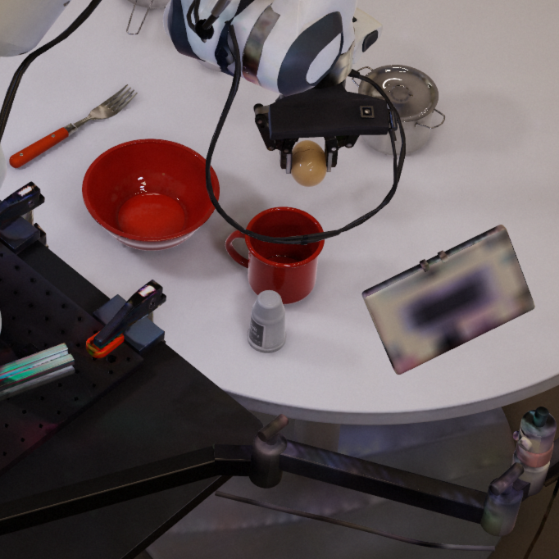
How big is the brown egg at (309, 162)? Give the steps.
True size: about 4.4 cm
Endpoints: (309, 149), (309, 186)
Size in the image = 186 - 149 = 37 px
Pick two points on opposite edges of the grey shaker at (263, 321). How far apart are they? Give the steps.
True size: about 4.0 cm
Endpoints: (250, 321), (285, 321)
Size in the image = 285 - 250 = 35 px
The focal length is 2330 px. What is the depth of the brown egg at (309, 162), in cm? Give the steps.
Depth = focal length * true size / size in the image = 2330 * 4.4 / 37 = 277.1 cm
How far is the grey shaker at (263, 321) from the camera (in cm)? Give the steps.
Depth = focal length * true size / size in the image = 2330 * 4.0 / 35 = 266.3 cm
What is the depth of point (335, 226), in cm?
281.4
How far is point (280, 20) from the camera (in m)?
2.494
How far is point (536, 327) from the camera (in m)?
2.718
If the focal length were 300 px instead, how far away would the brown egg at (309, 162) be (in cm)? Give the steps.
Depth = focal length * true size / size in the image = 300 * 4.4 / 37 = 35.7 cm
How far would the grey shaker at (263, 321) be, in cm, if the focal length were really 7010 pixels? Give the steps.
Depth = focal length * true size / size in the image = 7010 * 4.0 / 35 = 801.1 cm
